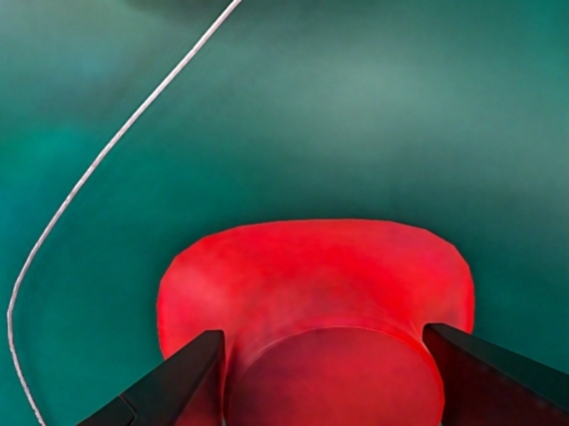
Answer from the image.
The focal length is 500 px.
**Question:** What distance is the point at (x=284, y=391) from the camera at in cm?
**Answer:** 9.1cm.

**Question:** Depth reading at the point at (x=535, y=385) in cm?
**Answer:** 7.3cm.

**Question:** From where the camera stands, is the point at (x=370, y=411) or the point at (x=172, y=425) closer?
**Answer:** The point at (x=172, y=425).

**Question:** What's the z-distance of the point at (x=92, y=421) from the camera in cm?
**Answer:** 6.4cm.

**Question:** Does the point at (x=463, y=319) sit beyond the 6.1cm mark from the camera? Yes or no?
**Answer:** Yes.

